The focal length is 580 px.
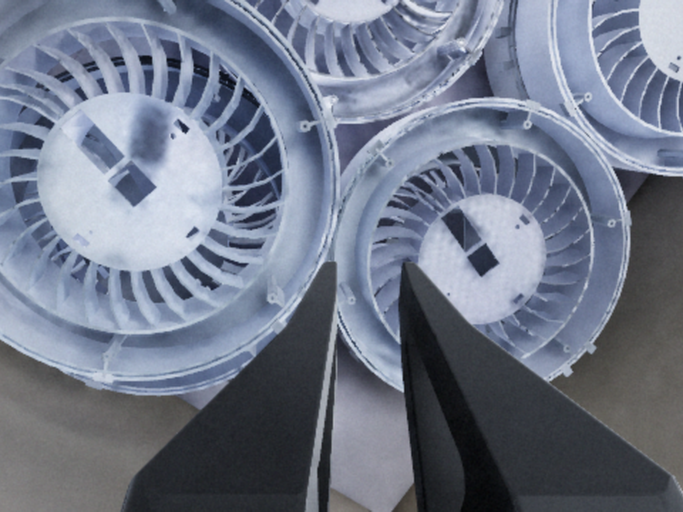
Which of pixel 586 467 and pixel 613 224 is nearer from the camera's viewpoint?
pixel 586 467

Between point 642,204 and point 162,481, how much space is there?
38.9 centimetres

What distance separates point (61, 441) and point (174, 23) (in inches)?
7.71

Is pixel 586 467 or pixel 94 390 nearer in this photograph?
pixel 586 467

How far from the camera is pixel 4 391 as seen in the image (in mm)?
275

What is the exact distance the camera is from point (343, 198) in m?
0.275

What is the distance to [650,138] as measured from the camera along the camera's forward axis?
32.1 cm

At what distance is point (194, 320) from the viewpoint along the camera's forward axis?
0.232 metres

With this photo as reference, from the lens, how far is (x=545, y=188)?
29.2cm

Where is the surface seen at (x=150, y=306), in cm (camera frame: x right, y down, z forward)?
(-8.0, 2.1, 24.1)

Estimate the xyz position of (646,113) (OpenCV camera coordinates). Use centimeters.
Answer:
(15.6, -7.3, 29.6)

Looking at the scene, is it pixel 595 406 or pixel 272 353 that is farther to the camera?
pixel 595 406

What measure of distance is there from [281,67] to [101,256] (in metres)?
0.106

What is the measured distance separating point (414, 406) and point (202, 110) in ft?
0.517

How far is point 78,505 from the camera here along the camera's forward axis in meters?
0.243

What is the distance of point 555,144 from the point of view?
0.314 m

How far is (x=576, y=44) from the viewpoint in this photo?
28.7 centimetres
